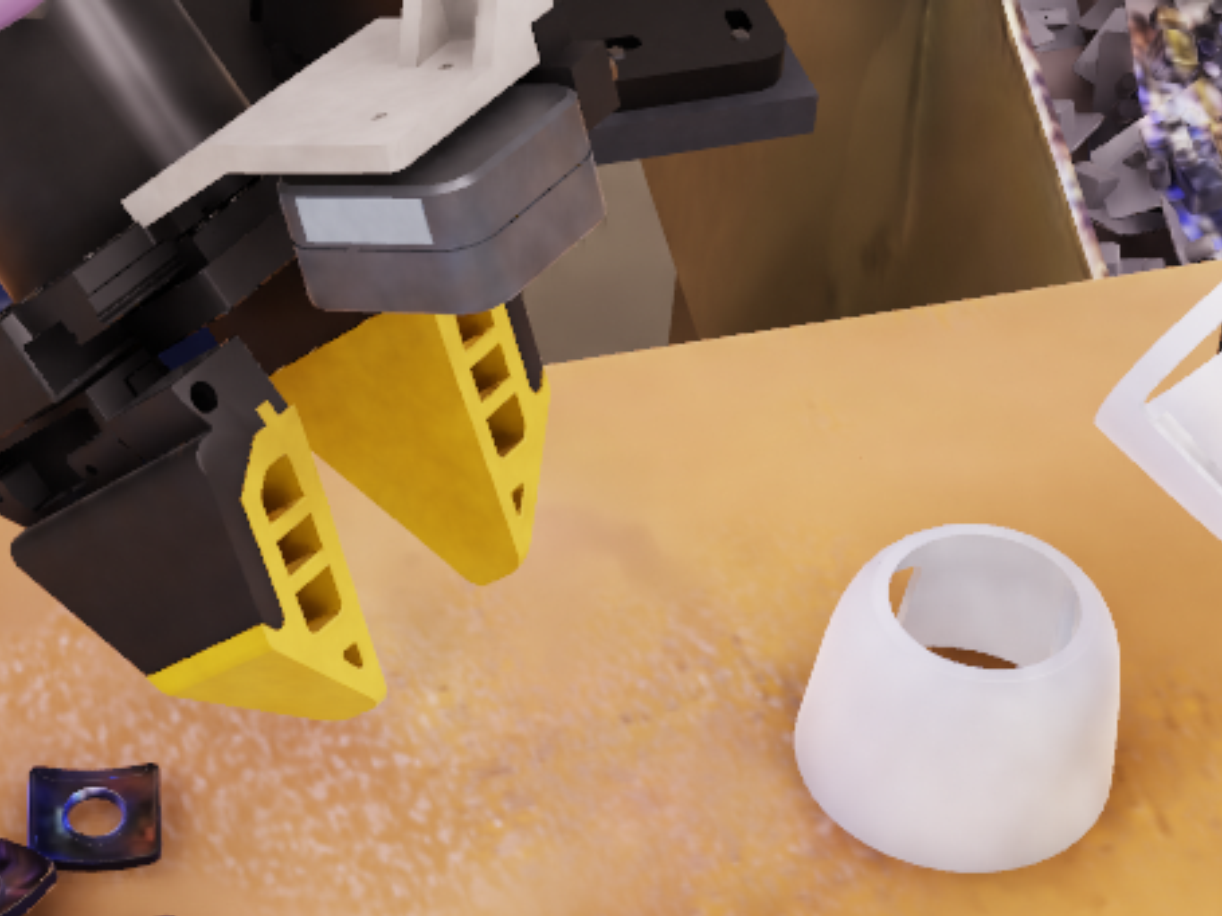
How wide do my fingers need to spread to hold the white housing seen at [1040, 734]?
Looks like 6.3 cm.
